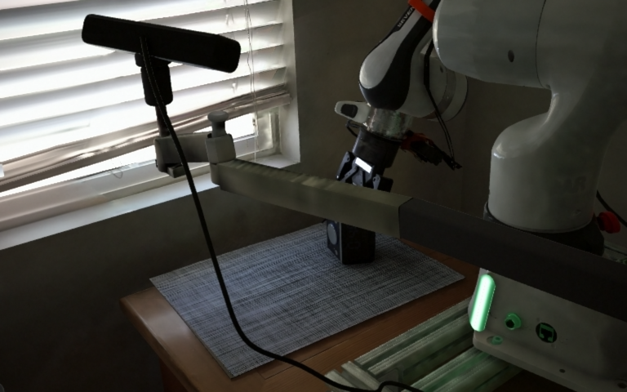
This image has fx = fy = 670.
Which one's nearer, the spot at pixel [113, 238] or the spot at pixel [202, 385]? spot at pixel [202, 385]
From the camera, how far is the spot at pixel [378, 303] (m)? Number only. 1.092
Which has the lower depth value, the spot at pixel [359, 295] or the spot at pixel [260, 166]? spot at pixel [260, 166]
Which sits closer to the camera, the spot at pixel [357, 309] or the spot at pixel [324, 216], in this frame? spot at pixel [324, 216]
